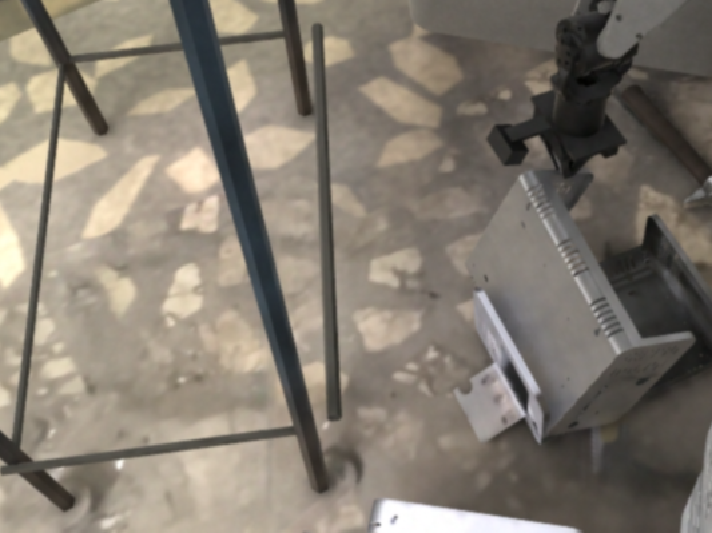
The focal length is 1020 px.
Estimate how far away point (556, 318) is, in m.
1.169
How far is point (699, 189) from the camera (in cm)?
139.5
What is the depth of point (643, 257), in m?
1.370
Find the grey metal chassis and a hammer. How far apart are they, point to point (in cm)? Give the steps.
Grey metal chassis: pixel (543, 343), depth ≈ 119.5 cm
Hammer: pixel (692, 162), depth ≈ 141.7 cm
Gap in the image plane ≈ 33.4 cm
Depth gap = 141.7 - 119.5 = 22.2 cm
Total distance = √(gap in the image plane² + depth gap²) = √(33.4² + 22.2²) = 40.1 cm
